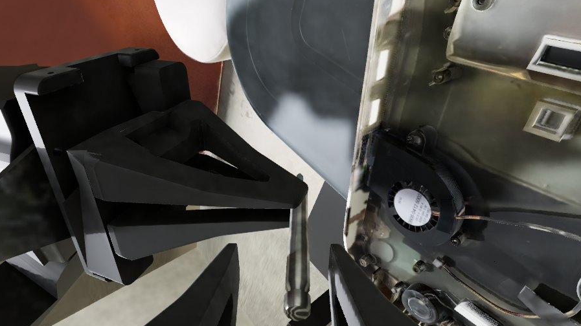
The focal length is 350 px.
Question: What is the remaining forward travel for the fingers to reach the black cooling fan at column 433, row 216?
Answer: The approach depth from the fingertips to the black cooling fan at column 433, row 216 is about 5.9 centimetres.

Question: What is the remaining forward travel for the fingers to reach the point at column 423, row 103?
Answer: The approach depth from the fingertips to the point at column 423, row 103 is about 7.8 centimetres.

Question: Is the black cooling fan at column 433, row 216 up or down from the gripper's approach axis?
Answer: For pointing at the black cooling fan at column 433, row 216, the required vertical shift in the gripper frame is down.

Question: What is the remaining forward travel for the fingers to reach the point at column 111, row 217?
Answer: The approach depth from the fingertips to the point at column 111, row 217 is about 3.2 centimetres.

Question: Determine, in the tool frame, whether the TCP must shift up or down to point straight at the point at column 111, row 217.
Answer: In the gripper's own frame, pointing straight at the point at column 111, row 217 requires the gripper to move down.

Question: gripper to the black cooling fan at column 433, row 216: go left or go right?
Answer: Relative to my fingers, the black cooling fan at column 433, row 216 is on my right.

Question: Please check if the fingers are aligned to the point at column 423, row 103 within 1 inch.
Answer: No.

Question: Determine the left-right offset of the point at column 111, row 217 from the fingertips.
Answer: The lateral offset of the point at column 111, row 217 from the gripper fingertips is 7.2 centimetres left.

